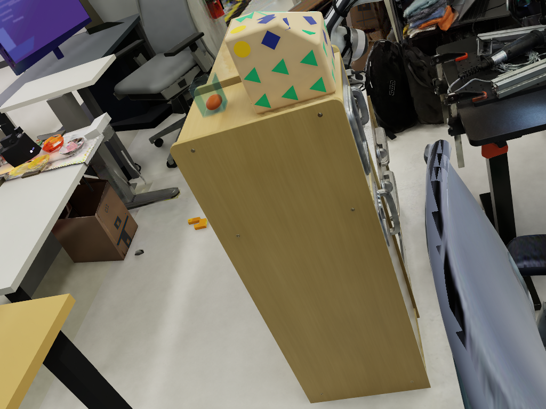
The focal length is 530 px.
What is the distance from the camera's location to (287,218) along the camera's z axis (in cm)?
123.4

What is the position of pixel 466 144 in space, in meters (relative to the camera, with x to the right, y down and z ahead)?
(0.909, -0.281, 2.474)

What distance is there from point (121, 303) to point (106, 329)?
15.2cm

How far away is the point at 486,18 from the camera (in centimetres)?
240.1

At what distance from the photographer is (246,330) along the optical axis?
6.753 feet

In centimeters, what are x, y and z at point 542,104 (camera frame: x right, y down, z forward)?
(67.7, -25.1, 132.4)

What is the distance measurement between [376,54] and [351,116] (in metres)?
1.653

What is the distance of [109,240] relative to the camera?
265.9 cm

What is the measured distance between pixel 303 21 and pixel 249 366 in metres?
1.291

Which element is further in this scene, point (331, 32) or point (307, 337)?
point (331, 32)

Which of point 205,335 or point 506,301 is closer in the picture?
point 506,301

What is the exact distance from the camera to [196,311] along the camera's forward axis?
224.3cm

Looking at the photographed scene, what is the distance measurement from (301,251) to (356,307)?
9.82 inches

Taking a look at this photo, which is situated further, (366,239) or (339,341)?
(339,341)

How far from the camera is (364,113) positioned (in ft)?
4.256

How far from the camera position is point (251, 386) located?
1846 millimetres

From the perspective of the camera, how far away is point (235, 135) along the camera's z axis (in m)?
1.103
